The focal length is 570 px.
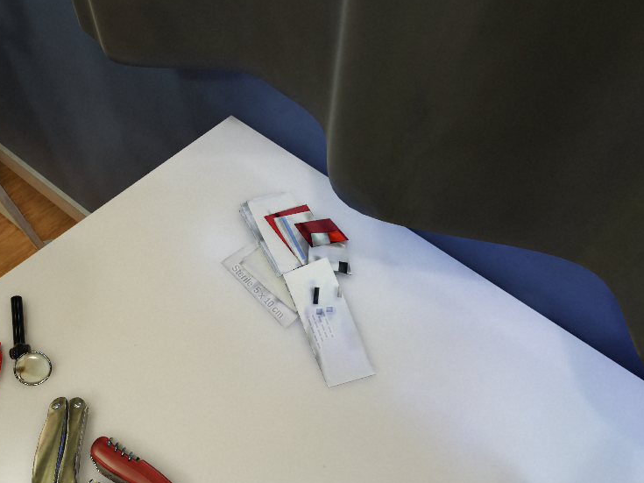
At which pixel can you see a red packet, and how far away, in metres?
(330, 230), 0.652 metres

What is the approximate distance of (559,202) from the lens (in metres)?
0.455

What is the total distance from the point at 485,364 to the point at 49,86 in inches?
38.07

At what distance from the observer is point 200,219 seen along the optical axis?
0.655 meters

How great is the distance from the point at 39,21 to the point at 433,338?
83.6 cm

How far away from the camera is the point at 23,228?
121.8 centimetres

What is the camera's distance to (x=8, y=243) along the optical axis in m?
1.469

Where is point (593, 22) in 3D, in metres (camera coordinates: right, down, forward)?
(0.160, -0.129, 0.333)

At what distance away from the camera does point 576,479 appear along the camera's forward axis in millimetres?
520

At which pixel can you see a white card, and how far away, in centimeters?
[317,252], 62.7 centimeters

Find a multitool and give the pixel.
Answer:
[62,433]

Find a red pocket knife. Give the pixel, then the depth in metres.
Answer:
(106, 457), 0.481 metres

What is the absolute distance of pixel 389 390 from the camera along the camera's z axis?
55.4cm

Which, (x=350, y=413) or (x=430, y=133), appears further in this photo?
(x=350, y=413)

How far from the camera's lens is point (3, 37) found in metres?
1.086

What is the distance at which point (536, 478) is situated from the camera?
0.517m

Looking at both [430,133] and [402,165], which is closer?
[430,133]

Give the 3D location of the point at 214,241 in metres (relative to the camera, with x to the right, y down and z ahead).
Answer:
(-0.122, 0.000, 0.639)

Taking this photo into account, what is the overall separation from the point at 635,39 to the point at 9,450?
570mm

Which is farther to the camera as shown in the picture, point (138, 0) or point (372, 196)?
point (138, 0)

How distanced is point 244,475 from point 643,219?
0.391 meters
